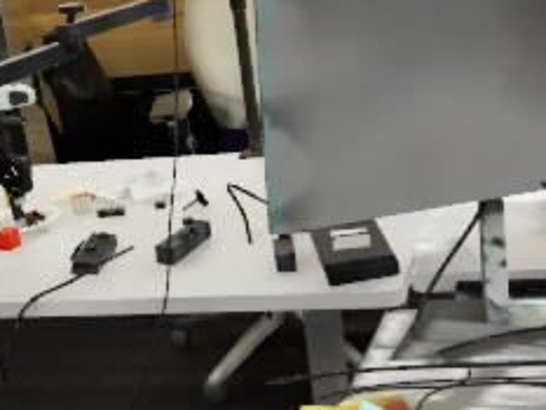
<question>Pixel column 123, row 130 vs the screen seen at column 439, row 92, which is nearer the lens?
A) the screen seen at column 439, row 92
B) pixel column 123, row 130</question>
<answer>A) the screen seen at column 439, row 92</answer>
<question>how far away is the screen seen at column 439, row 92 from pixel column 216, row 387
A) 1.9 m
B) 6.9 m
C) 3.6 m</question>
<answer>A) 1.9 m</answer>
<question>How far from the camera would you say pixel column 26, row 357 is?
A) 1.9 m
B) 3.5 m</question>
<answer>B) 3.5 m</answer>
